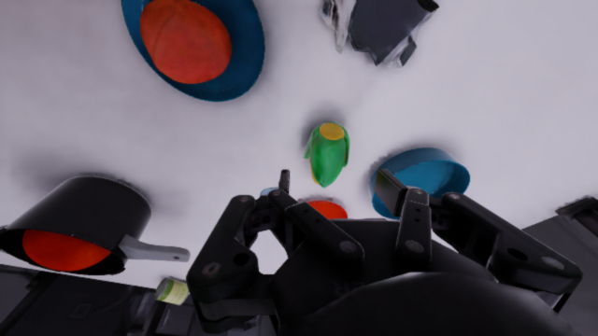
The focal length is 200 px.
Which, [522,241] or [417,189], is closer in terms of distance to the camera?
[522,241]

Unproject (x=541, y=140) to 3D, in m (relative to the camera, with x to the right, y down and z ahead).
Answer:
(0.283, -0.032, 0.235)

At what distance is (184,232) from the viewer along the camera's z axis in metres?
0.354

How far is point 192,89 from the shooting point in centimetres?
18.2

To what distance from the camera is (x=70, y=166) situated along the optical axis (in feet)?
0.815

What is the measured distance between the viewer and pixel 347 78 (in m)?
0.185

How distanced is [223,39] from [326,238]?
144mm

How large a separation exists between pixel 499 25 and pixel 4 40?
1.290 ft

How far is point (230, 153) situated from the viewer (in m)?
0.239

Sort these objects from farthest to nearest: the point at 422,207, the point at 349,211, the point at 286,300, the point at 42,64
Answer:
the point at 349,211 → the point at 42,64 → the point at 422,207 → the point at 286,300

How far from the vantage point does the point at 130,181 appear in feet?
0.877

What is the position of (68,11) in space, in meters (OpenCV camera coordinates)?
(-0.170, -0.116, 0.149)

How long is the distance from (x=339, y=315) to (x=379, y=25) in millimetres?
182

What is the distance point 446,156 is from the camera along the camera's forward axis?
0.732 ft

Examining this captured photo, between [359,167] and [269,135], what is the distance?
12.0 centimetres

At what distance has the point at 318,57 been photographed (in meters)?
0.172

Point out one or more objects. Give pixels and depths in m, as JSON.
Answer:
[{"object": "black pot", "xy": [108, 222], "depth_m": 0.229}, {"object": "reddish-orange toy", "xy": [189, 49], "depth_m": 0.124}, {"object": "small green can", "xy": [172, 287], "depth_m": 0.467}]

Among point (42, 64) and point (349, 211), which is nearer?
point (42, 64)
